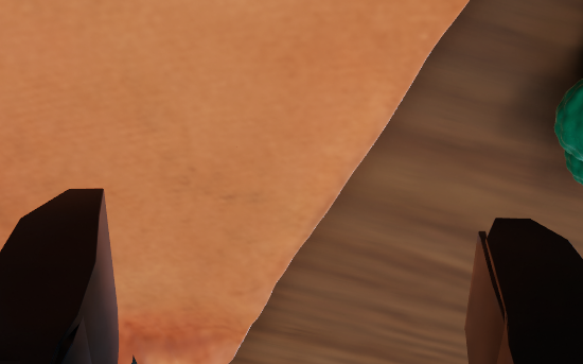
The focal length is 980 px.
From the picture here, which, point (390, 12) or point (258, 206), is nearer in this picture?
point (390, 12)

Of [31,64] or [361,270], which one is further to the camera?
[361,270]

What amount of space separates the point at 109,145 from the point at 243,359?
84 mm

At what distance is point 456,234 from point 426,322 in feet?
0.109

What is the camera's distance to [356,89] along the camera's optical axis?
8.79 inches

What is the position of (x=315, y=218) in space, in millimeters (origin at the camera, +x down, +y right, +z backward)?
(9, 6, -248)

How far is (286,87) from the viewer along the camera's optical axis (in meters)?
0.224

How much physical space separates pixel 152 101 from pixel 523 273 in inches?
4.72

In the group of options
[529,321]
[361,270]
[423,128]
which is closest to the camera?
[529,321]

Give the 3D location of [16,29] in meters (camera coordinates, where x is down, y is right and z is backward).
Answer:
(-0.033, -0.060, -0.213)

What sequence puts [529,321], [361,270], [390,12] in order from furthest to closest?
[361,270]
[390,12]
[529,321]

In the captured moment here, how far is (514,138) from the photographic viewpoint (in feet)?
0.776

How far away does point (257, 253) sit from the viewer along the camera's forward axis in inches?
10.02

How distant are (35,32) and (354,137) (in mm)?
76

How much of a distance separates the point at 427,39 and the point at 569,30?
3.2 centimetres

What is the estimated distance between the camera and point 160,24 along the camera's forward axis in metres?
0.213

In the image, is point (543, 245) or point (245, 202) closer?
point (543, 245)

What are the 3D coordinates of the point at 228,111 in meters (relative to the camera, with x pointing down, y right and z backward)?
(-0.016, -0.015, -0.228)

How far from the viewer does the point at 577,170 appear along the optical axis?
225mm

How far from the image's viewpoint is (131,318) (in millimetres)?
269

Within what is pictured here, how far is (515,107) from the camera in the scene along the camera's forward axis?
0.231 m

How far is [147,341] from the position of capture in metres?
0.272

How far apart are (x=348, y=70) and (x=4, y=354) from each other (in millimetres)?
125
